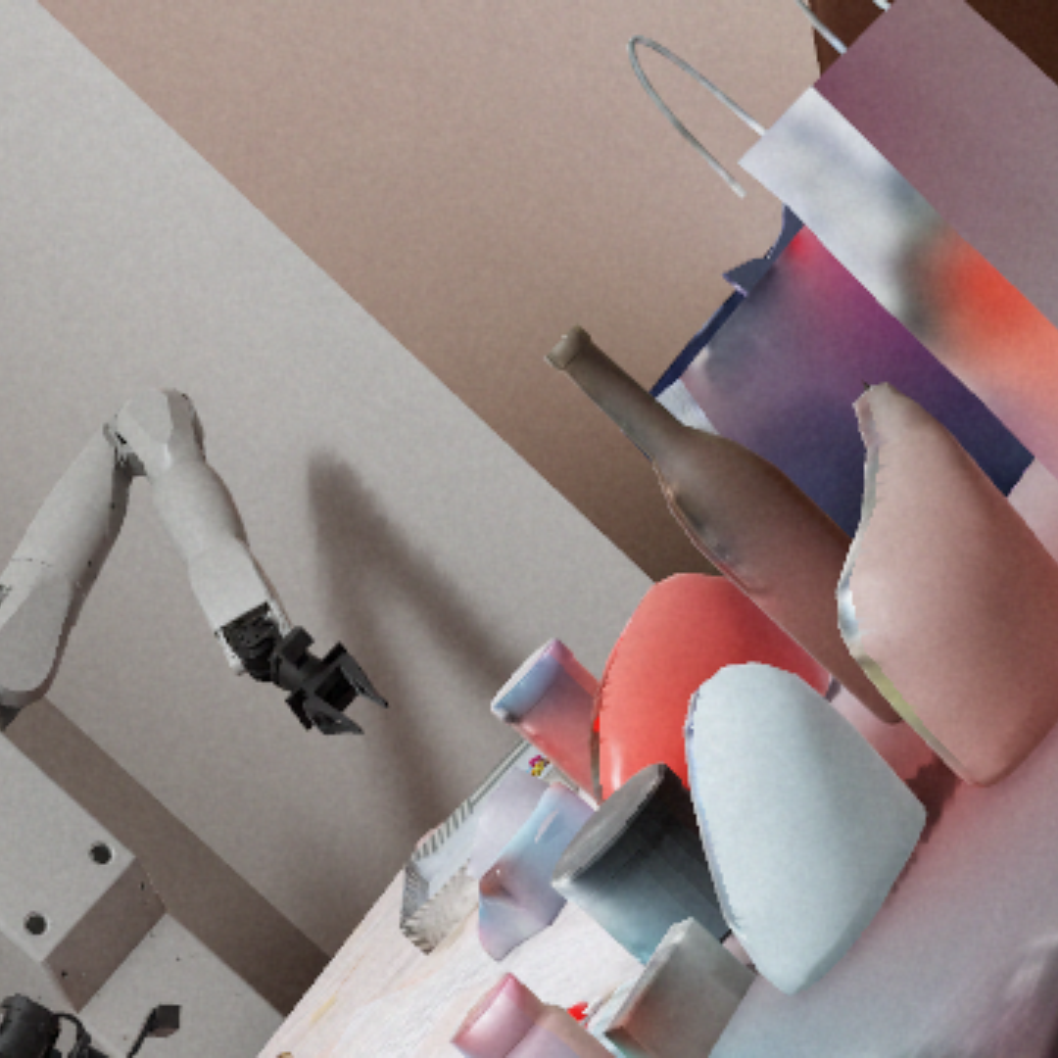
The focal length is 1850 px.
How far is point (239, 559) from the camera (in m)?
2.452
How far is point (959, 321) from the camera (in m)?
1.077
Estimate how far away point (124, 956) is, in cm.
228.6
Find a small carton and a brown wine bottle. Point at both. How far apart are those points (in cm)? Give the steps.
Small carton: at (677, 1021), depth ~ 100.9 cm
Brown wine bottle: at (742, 506), depth ~ 115.6 cm
Gap in the image plane ~ 28.7 cm
Depth gap = 115.6 - 100.9 = 14.7 cm
Total distance = sqrt(gap in the image plane**2 + depth gap**2) = sqrt(28.7**2 + 14.7**2) = 32.2 cm
